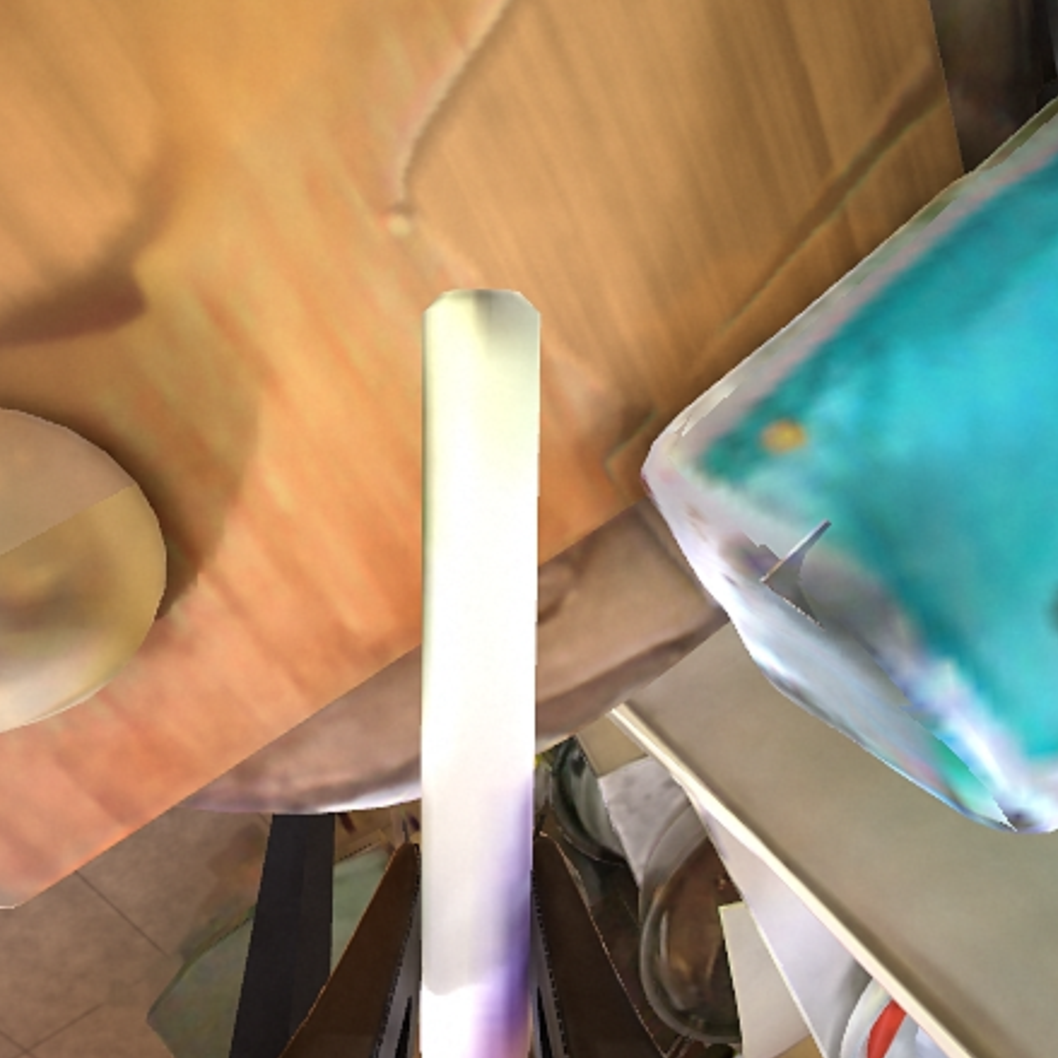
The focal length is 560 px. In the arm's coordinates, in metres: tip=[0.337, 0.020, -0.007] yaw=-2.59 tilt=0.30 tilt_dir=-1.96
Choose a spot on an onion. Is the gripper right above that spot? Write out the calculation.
Onion: at (20, 613)
Where the gripper would land: (421, 672)
Error right in the image ≈ -0.073 m
Error up in the image ≈ 0.041 m
Image right, in the arm's axes = (cos(yaw), sin(yaw)) = (cos(-2.59), sin(-2.59)) = (-0.852, -0.524)
Image up, in the arm's axes = (-sin(yaw), cos(yaw)) = (0.524, -0.852)
Move = error right × image right + error up × image up = -0.073 × (-0.852, -0.524) + 0.041 × (0.524, -0.852) = (0.084, 0.003) m
Goal = tip + move = (0.337, 0.020) + (0.084, 0.003) = (0.421, 0.023) m
Distance to move = √(0.084² + 0.003²) = 0.084 m
Lined up (within 0.02 m)? 0.084 ≥ 0.02, so no
